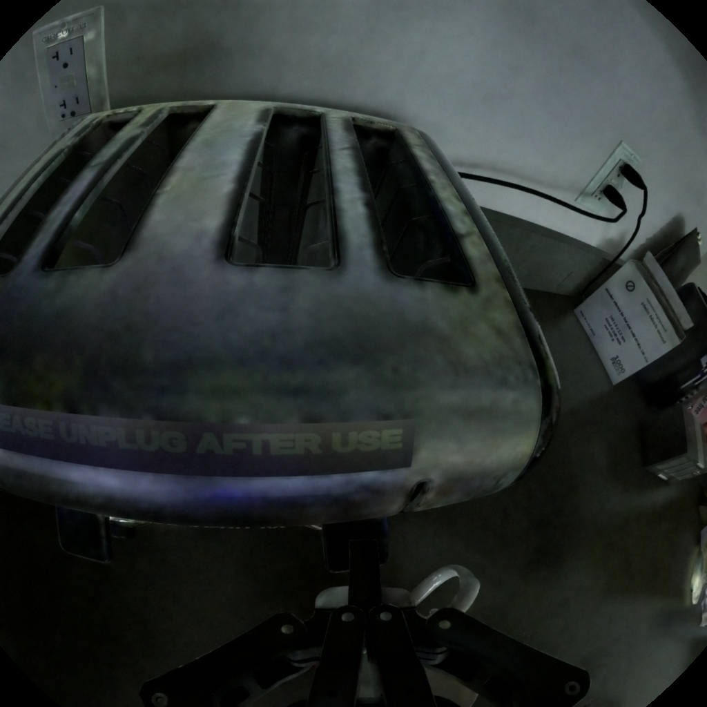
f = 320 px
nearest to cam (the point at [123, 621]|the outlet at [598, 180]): the point at [123, 621]
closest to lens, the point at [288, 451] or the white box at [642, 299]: the point at [288, 451]
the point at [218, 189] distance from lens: 4 inches
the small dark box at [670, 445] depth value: 11 inches
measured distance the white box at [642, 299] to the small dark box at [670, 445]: 9 inches
